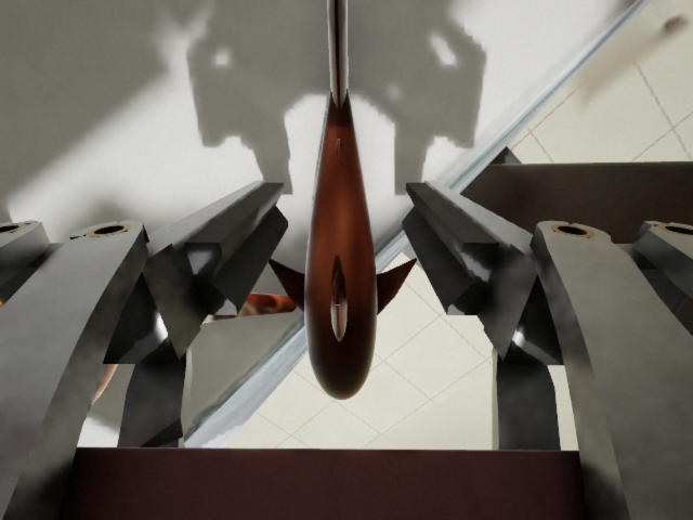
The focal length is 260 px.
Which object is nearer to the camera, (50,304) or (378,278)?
(50,304)

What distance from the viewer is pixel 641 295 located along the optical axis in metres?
0.028

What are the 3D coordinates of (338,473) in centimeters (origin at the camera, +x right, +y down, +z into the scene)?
(-0.1, 1.4, 1.8)

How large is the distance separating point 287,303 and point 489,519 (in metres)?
0.135

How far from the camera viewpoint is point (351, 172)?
0.333ft

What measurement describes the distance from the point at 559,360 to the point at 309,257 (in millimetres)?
88

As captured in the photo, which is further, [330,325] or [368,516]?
[330,325]

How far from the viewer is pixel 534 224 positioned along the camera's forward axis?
322 millimetres

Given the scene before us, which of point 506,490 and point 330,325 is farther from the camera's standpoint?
point 330,325

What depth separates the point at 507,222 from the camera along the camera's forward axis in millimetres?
63

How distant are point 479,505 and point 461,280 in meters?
0.052

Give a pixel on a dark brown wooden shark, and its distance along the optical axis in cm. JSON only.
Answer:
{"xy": [349, 297], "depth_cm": 11.1}

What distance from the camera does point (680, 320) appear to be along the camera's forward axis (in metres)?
0.164

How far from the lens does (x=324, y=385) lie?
0.454ft

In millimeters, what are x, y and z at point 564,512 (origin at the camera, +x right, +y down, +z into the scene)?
(13, 15, 16)

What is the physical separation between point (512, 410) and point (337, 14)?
0.344 ft

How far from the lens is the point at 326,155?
0.101 meters

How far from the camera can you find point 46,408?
1.7cm
